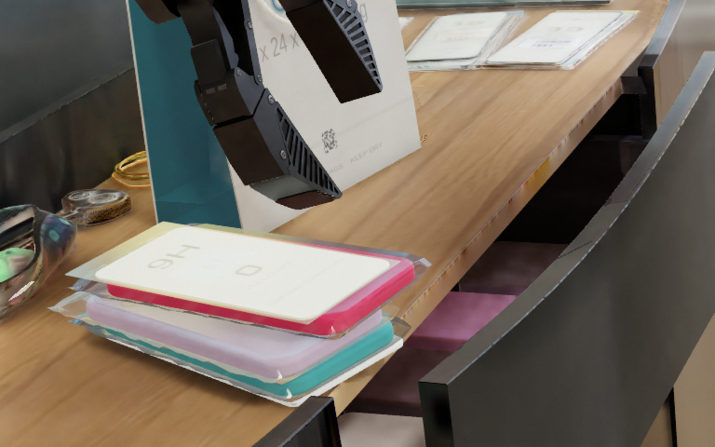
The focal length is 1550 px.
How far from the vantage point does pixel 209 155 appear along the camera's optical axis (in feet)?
3.261

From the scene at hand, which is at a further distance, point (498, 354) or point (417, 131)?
point (417, 131)

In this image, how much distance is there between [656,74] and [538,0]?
25.5cm

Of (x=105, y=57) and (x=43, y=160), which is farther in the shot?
(x=105, y=57)

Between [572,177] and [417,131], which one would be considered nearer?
[417,131]

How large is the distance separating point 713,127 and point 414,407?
320 mm

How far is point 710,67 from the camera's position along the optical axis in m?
1.137

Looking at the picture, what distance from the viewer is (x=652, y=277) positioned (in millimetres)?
1002

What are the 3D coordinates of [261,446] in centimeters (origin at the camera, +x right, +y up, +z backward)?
(-4.3, -10.0, -69.5)

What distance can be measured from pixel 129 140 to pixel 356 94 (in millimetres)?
335

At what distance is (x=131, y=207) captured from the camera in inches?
41.71

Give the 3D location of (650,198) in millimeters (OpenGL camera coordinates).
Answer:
(186, 16, -987)

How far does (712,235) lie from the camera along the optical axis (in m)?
1.153

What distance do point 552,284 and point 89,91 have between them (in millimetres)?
422

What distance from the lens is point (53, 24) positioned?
112.0 cm

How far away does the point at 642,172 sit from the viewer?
985 mm

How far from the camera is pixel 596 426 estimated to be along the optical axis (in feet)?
2.989
